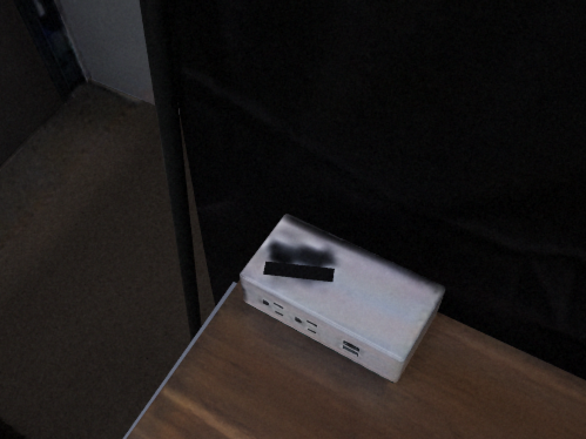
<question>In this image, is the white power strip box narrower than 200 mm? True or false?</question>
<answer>true</answer>
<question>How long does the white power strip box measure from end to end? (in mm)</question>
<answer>Around 141 mm long.</answer>
